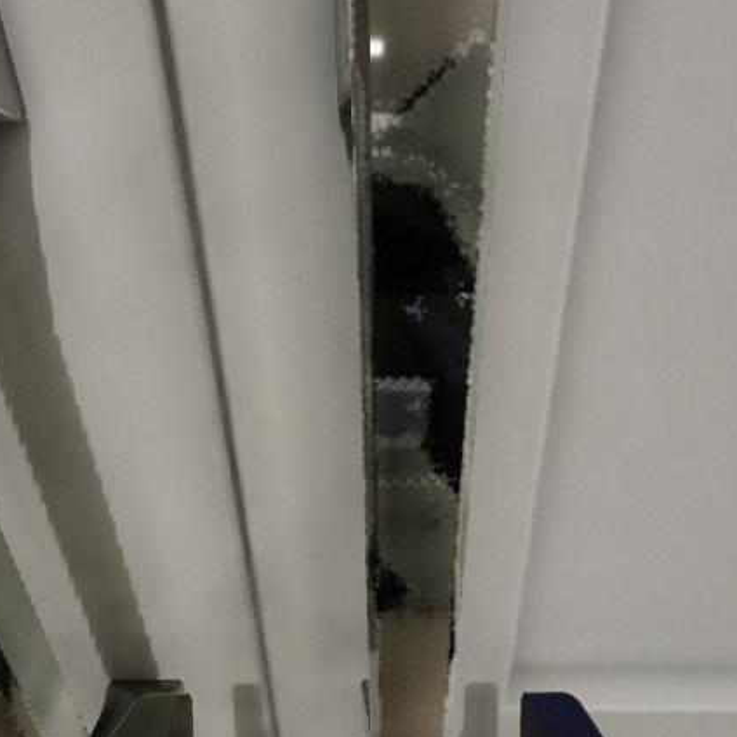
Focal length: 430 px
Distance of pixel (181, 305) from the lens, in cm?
Looks like 6.9 cm.
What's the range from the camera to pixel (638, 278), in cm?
About 7.6 cm.
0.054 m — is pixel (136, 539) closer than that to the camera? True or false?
false
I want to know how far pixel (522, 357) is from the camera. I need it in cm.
7.1 cm or so.
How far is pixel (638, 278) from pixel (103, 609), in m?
About 0.128 m, straight-line.
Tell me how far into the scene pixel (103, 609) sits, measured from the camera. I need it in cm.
Looks like 9.2 cm.
